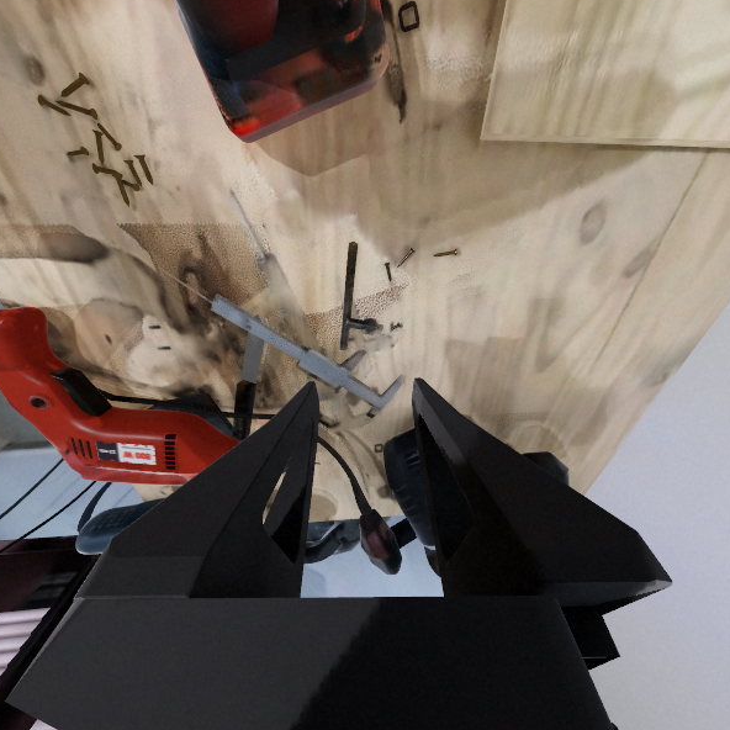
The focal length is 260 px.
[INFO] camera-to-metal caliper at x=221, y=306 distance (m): 0.260
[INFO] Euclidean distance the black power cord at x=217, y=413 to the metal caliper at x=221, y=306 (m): 0.133
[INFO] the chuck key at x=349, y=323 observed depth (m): 0.282
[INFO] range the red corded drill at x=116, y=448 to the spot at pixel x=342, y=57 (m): 0.389
